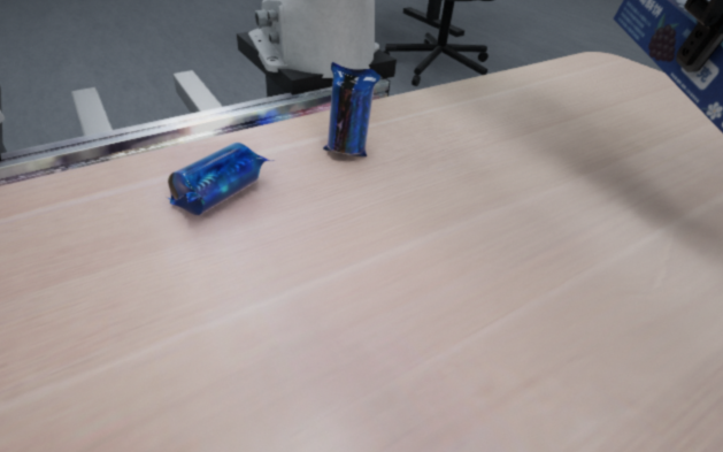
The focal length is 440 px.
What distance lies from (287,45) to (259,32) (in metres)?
0.148

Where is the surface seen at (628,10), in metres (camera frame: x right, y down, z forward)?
(0.265, -0.215, 0.438)

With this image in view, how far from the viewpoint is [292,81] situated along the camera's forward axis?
56.3 cm

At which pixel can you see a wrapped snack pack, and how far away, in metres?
(345,91), 0.426 metres

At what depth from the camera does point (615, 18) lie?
1.494 ft

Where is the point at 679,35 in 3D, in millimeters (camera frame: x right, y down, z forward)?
(277, -167, 387)

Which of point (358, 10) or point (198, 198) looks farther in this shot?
point (358, 10)

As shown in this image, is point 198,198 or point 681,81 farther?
point 681,81

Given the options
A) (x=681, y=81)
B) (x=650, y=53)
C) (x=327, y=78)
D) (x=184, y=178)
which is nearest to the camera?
(x=184, y=178)

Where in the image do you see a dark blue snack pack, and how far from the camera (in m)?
[208, 191], 0.374 m

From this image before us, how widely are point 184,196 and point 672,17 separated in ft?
1.502

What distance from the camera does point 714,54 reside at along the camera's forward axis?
14.20 inches

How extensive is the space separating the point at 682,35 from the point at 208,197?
0.435 metres

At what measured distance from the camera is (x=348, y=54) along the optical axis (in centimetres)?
58.2

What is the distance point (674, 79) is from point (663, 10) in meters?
0.064

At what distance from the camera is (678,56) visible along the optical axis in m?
0.378

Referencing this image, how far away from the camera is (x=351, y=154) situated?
18.79 inches

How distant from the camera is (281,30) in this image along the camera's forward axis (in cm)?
56.6

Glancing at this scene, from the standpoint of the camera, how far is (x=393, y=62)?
639mm
